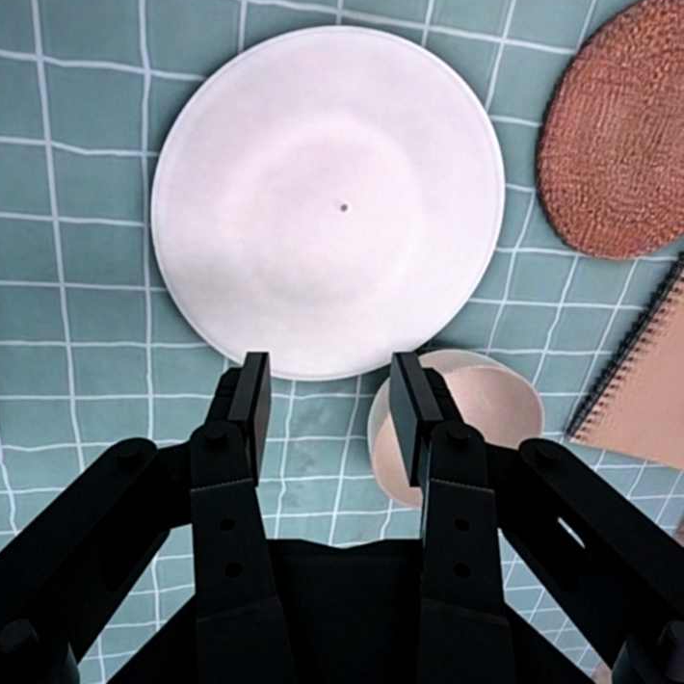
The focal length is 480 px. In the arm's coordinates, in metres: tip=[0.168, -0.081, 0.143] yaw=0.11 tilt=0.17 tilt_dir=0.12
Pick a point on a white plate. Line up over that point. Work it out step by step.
White plate: pixel (363, 171)
Where the gripper would land: (279, 243)
Offset right in the image: about 0.051 m
Offset up in the image: about 0.041 m
Image right, in the arm's axes = (cos(yaw), sin(yaw)) = (cos(0.11), sin(0.11)) = (0.994, 0.110)
Image up, in the arm's axes = (-sin(yaw), cos(yaw)) = (-0.110, 0.994)
Move = offset right * image right + offset up * image up = 0.051 * (0.994, 0.110) + 0.041 * (-0.110, 0.994) = (0.046, 0.046) m
Target = tip + move = (0.168, -0.081) + (0.046, 0.046) = (0.214, -0.035) m
Length of the move = sqrt(0.046^2 + 0.046^2) = 0.065 m
Lined up already (within 0.02 m)? 0.065 >= 0.02, so no
